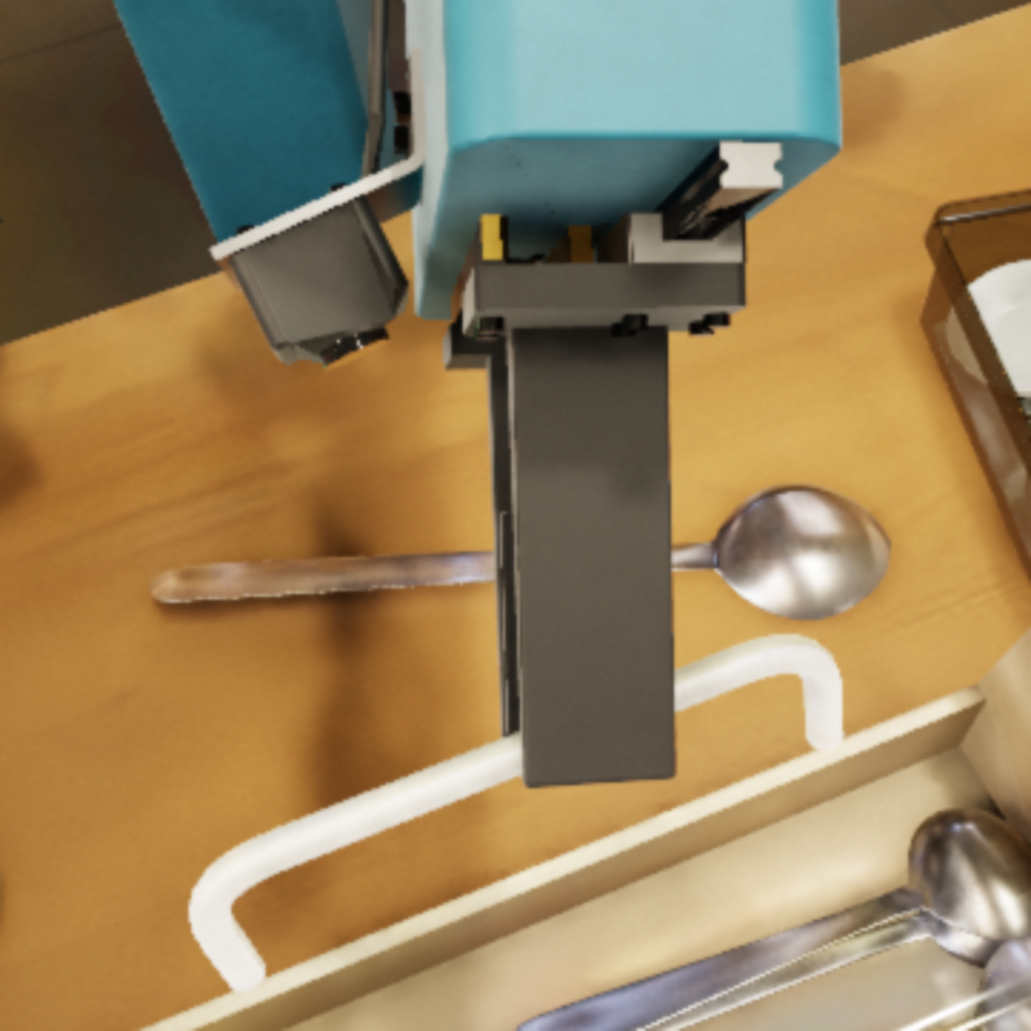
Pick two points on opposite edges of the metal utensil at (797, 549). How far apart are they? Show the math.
Physical size ≈ 7.3 cm
Opposite edges: (725, 518), (879, 585)
Size in pixels = sqrt((879 - 725)^2 + (585 - 518)^2) = 168 px
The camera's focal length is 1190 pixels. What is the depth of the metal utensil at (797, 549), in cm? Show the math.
Distance from the camera = focal length * physical size / size in pixels = 1190 * 7.3 / 168 = 51.7 cm
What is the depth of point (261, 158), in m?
0.86
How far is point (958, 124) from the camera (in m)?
0.68
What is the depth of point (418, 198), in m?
0.21
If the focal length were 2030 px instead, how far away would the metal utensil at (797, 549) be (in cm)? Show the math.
Distance from the camera = focal length * physical size / size in pixels = 2030 * 7.3 / 168 = 88.2 cm
